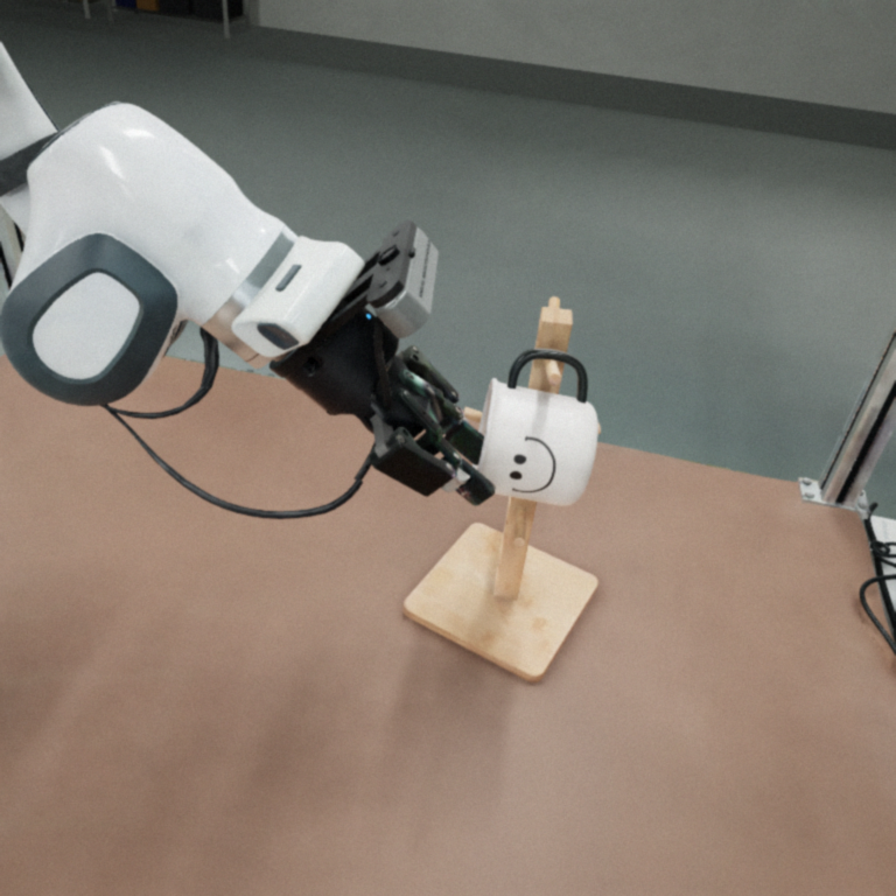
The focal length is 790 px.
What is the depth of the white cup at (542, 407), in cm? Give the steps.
Physical size: about 12.0 cm
Edges: (526, 499), (553, 350)
Size in pixels = sqrt((553 - 526)^2 + (499 - 350)^2) = 151 px
Distance = focal length * physical size / size in pixels = 790 * 12.0 / 151 = 62.8 cm
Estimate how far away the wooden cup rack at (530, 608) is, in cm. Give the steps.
Physical size: about 16.2 cm
Edges: (451, 546), (576, 623)
Size in pixels = sqrt((576 - 451)^2 + (623 - 546)^2) = 147 px
Distance = focal length * physical size / size in pixels = 790 * 16.2 / 147 = 87.1 cm
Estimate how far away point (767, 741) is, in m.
0.740
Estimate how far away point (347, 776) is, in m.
0.678
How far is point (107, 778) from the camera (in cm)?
65.9
